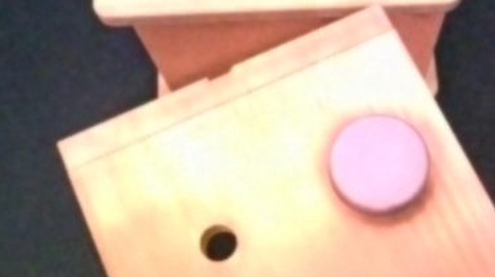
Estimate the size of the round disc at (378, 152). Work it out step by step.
Physical size: about 3.4 cm
Endpoints: (378, 113), (378, 217)
Apparent size = 217 - 113 = 104 px
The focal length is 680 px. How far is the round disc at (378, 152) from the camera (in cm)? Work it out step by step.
Distance = focal length * physical size / apparent size = 680 * 3.4 / 104 = 22.2 cm
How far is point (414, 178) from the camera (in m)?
0.219
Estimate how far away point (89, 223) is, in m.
0.226
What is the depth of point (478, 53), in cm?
38.1
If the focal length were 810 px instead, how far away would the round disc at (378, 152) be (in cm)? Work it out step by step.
Distance = focal length * physical size / apparent size = 810 * 3.4 / 104 = 26.5 cm
